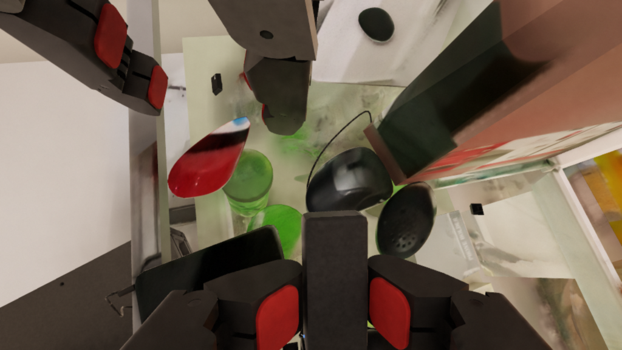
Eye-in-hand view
What depth does the camera see the black computer mouse seen at (361, 186) at?
Options: 366 millimetres | 182 millimetres
366 millimetres
What depth does the camera see the black speaker seen at (415, 226) at?
Options: 212 millimetres | 123 millimetres | 366 millimetres | 629 millimetres
366 millimetres
What depth does the camera see the surface at (150, 281) at?
Options: 308 millimetres | 586 millimetres | 1115 millimetres
308 millimetres
What depth does the camera see the surface at (267, 70) at?
Options: 74 millimetres | 143 millimetres
143 millimetres
